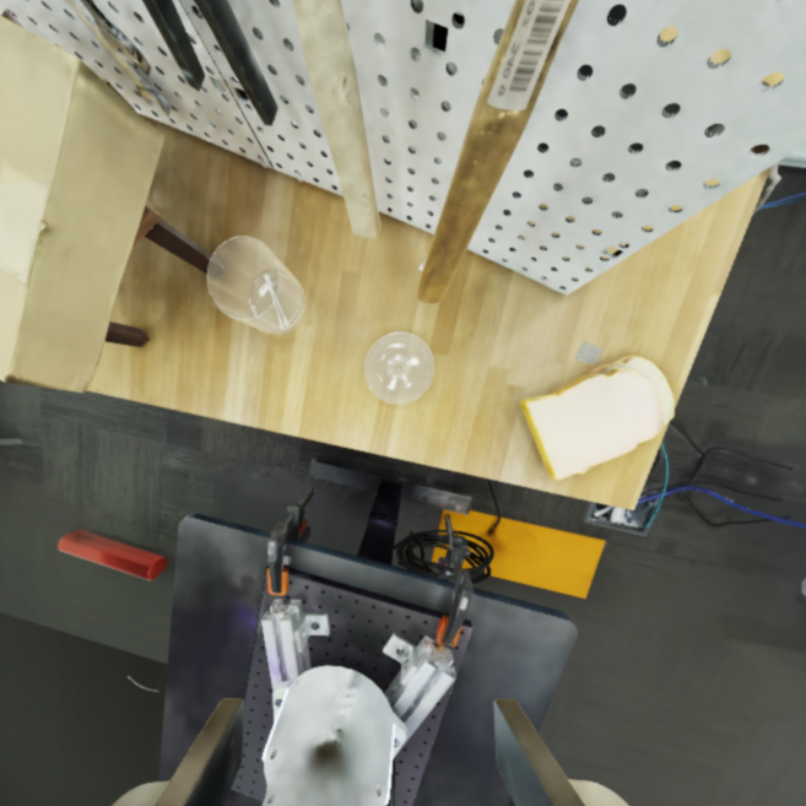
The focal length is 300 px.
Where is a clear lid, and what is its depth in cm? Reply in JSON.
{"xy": [395, 376], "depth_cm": 38.6}
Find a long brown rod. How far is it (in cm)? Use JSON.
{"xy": [502, 86], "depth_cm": 13.0}
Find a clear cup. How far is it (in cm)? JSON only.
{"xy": [257, 307], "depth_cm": 41.5}
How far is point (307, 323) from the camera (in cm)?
42.1
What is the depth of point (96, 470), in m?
1.389
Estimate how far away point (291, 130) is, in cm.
30.9
